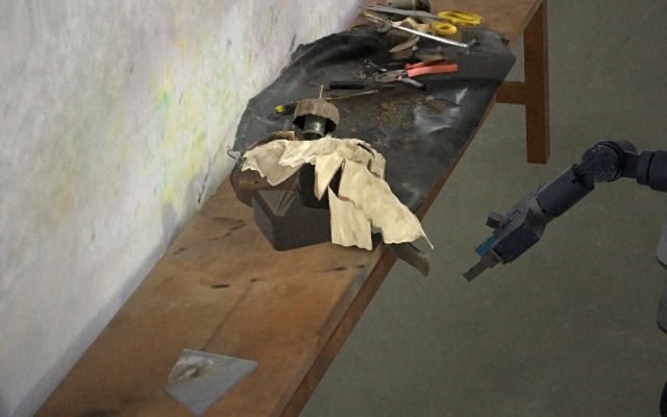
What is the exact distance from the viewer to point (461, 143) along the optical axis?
3.915m

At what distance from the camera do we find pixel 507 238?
3393 millimetres

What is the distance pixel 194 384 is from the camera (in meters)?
3.187

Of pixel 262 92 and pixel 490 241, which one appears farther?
pixel 262 92

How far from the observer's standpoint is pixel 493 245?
3427 millimetres

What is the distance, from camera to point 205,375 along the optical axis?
10.521ft

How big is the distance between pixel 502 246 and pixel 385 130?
0.647m

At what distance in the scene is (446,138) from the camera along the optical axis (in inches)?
154.62

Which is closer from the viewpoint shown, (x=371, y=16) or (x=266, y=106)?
(x=266, y=106)

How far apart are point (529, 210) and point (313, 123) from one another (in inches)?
25.77

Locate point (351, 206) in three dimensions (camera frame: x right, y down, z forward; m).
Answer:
(0.033, -0.003, 3.546)

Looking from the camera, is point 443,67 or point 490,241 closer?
point 490,241

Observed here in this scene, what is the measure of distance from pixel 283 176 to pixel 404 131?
427mm

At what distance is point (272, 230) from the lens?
11.724ft

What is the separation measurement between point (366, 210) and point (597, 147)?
447 millimetres

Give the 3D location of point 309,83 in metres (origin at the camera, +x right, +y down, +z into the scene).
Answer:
(-0.053, -0.269, 4.215)

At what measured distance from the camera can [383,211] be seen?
3546 millimetres
